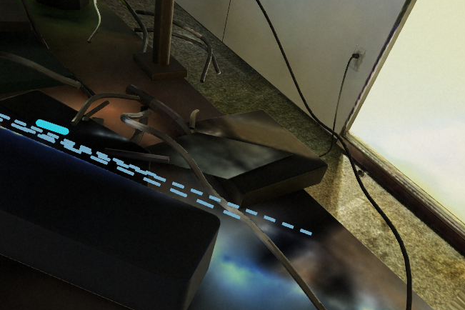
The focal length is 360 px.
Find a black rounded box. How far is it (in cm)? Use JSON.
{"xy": [40, 216], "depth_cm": 23.0}
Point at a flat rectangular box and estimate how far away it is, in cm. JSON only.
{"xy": [274, 176], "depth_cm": 38.5}
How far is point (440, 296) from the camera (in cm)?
148.8
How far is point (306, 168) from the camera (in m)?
0.41
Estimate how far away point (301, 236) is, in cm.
36.8
